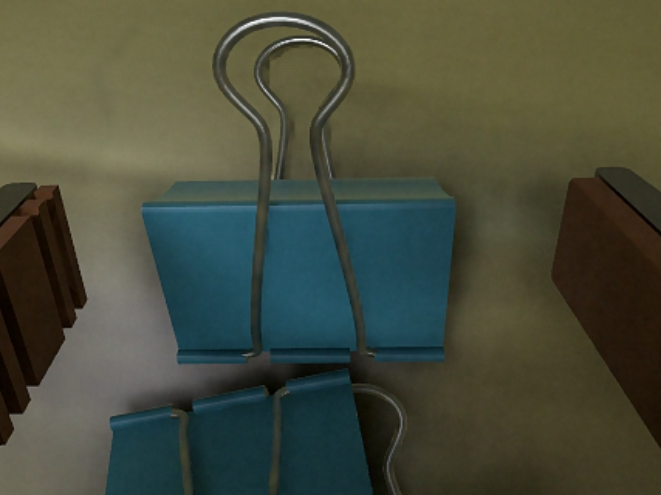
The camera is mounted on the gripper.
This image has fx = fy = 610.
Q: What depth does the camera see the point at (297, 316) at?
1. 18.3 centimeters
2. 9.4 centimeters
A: 2. 9.4 centimeters
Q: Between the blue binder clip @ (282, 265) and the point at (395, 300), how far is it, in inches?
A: 0.7 inches
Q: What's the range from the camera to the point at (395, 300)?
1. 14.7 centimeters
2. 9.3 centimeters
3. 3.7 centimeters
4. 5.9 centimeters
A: 2. 9.3 centimeters
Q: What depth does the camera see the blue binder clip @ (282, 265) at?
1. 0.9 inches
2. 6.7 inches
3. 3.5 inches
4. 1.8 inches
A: 3. 3.5 inches
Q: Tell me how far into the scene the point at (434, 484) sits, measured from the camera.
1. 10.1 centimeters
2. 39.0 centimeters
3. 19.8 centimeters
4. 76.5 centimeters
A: 1. 10.1 centimeters
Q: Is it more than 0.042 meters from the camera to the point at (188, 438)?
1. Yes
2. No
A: 1. Yes
